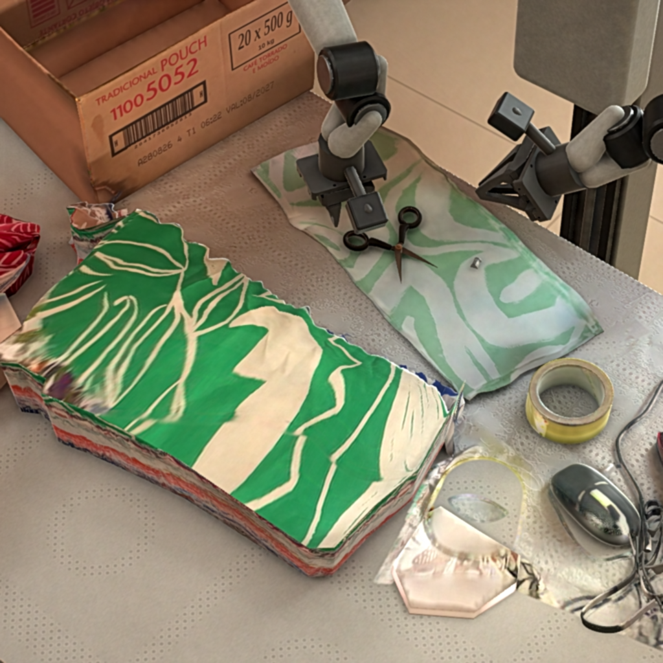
the black computer mouse @ (611, 516) camera range: 1.9 metres
the black handled scissors @ (410, 209) distance from lens: 2.3 metres
the yellow tape roll @ (588, 428) observed depth: 2.0 metres
camera range to the black cable @ (644, 526): 1.9 metres
pixel (111, 39) camera distance: 2.5 metres
estimated depth of pixel (610, 471): 2.0 metres
camera depth of pixel (614, 76): 2.1 metres
pixel (631, 288) depth from viewpoint: 2.2 metres
